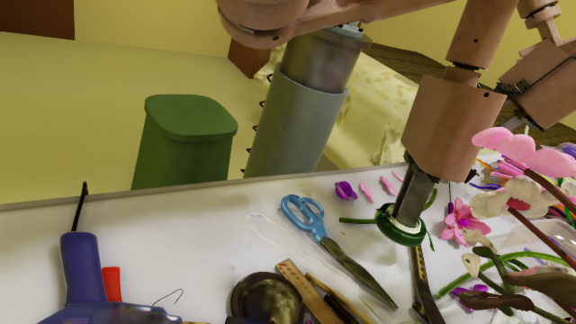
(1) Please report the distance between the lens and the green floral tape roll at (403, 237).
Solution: 0.408 m
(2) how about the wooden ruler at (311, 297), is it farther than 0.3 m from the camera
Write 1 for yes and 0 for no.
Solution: 1
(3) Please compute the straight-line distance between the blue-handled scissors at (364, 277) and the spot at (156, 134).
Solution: 0.937 m
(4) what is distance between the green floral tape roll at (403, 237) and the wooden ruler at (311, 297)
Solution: 0.141 m
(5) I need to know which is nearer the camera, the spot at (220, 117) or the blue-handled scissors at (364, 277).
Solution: the blue-handled scissors at (364, 277)
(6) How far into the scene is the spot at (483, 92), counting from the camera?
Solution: 0.303 m
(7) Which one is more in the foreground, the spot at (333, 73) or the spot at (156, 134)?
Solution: the spot at (333, 73)
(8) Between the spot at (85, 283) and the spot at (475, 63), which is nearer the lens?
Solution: the spot at (85, 283)
